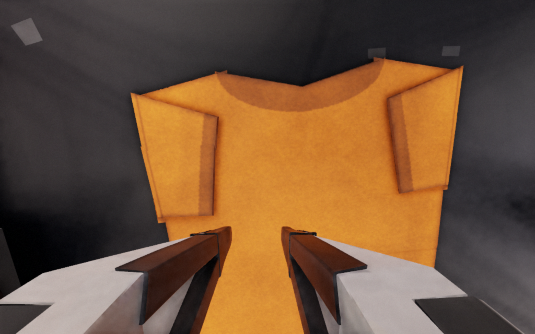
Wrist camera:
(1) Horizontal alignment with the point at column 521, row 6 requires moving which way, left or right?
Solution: Going by the photo, right.
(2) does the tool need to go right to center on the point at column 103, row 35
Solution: No.
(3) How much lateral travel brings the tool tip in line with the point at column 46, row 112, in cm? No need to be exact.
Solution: 21 cm left, approximately.
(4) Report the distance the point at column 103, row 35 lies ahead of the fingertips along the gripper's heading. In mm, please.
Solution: 73 mm.
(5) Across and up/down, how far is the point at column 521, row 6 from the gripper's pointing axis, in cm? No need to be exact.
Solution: You'd move 27 cm right and 19 cm up.
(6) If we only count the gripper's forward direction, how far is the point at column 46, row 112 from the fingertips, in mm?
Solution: 70 mm more.
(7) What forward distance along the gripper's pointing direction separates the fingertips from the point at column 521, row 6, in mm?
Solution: The point at column 521, row 6 is 96 mm ahead.
